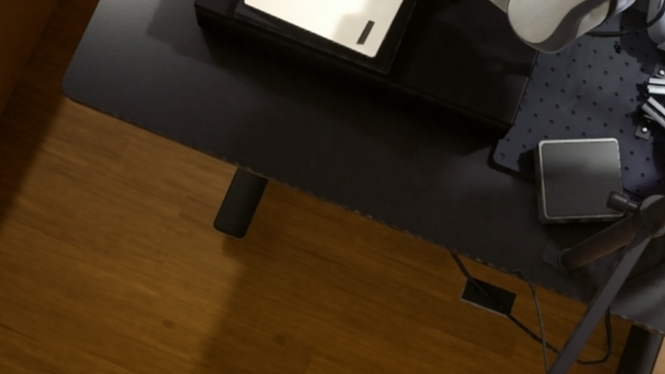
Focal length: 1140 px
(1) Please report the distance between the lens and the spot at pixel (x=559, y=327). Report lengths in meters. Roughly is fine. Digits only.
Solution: 2.4
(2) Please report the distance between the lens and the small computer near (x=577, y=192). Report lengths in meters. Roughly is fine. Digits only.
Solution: 1.6
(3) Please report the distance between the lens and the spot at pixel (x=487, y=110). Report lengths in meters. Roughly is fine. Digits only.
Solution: 1.6
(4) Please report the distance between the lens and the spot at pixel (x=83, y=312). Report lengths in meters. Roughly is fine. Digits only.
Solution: 2.3
